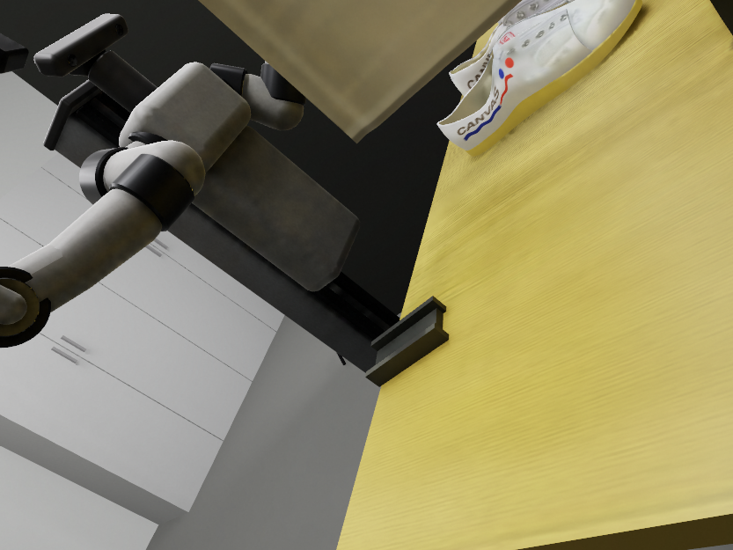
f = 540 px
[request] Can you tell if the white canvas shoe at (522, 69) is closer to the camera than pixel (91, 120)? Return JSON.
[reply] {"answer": true}
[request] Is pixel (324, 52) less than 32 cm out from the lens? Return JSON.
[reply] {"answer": false}
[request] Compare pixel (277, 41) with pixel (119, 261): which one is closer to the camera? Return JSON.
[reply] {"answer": "pixel (277, 41)"}
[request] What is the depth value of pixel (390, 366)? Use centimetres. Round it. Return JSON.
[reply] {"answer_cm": 50}
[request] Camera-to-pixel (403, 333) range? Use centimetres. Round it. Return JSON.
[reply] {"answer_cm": 53}
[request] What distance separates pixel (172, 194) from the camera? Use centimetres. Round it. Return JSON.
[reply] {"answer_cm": 71}
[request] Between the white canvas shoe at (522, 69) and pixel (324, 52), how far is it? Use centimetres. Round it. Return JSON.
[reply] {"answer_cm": 23}
